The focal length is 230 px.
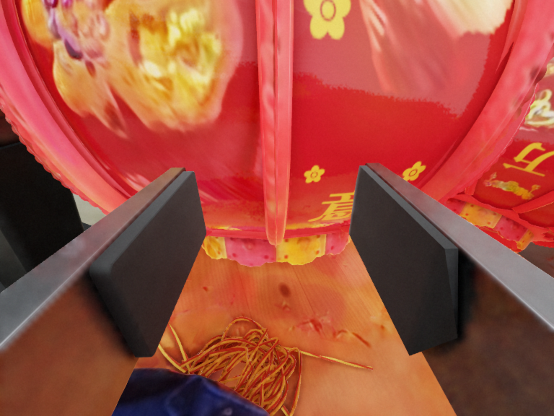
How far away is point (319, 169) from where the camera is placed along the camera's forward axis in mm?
142

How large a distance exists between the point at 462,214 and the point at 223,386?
1.952 ft

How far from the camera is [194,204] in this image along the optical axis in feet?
0.221

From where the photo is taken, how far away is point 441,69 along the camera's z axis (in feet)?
0.420

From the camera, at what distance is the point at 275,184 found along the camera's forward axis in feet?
0.400

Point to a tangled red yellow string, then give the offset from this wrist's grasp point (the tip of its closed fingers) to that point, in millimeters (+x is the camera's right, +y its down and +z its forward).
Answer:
(260, 373), offset (-20, 206, 212)

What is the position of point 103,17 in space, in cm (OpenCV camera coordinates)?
(-8.5, -9.3, 11.3)

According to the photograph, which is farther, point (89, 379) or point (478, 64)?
point (478, 64)

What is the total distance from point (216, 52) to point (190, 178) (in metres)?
0.078

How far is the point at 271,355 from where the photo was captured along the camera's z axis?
308 millimetres

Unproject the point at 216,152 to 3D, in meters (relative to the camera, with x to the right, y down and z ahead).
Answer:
(-0.035, -0.032, 0.133)

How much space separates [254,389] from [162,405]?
106mm

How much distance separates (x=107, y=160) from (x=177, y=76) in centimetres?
8.4

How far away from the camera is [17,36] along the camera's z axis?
0.411 ft

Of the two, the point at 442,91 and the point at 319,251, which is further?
the point at 319,251

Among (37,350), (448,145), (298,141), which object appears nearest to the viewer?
(37,350)

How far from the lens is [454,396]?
0.036m

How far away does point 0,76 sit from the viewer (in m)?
0.122
